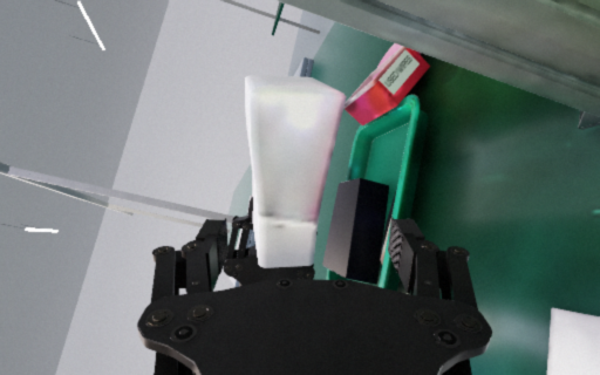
Estimate the extra distance from the camera to the surface at 595,341 compared with the surface at 213,244. A rough figure will do. Tell me briefly. About 8 cm.
What's the as-the-crow-flies distance from the red box at 372,99 to the surface at 598,370? A rough figure will do. Answer in a sentence. The distance is about 38 cm.
Is it the case that the red box at 372,99 lies farther from the camera than the surface at 449,305? Return a boolean. True
